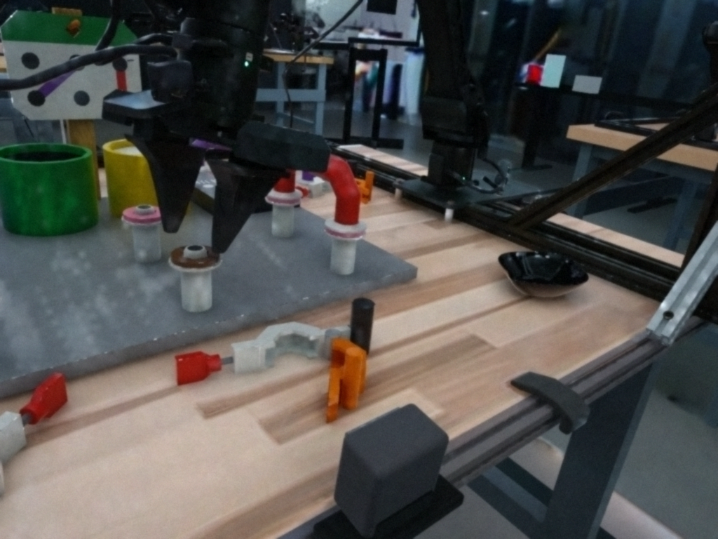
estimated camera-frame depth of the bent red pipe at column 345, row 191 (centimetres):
49
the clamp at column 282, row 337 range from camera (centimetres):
41
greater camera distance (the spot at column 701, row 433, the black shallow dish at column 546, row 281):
spot at column 701, row 433
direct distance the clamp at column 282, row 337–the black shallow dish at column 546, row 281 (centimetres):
32
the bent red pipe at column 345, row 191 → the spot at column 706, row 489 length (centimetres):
151
